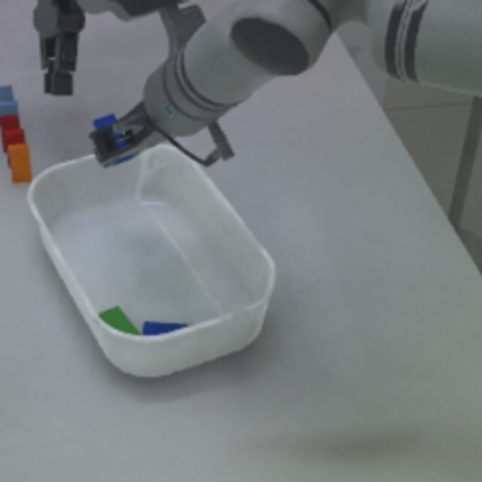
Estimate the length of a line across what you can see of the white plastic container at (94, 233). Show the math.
Actual span ≈ 16.6 cm
Edge pixels: (73, 297), (233, 208)
Span in pixels = √((233 − 73)² + (297 − 208)²) = 183 px
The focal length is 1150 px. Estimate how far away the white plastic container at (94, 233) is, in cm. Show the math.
Distance from the camera = focal length × actual span ÷ span in pixels = 1150 × 16.6 ÷ 183 = 104.3 cm
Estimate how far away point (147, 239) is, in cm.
107.5
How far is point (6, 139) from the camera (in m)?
1.137
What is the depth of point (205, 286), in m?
1.027
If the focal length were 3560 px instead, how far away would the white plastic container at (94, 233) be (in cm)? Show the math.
Distance from the camera = focal length × actual span ÷ span in pixels = 3560 × 16.6 ÷ 183 = 322.9 cm
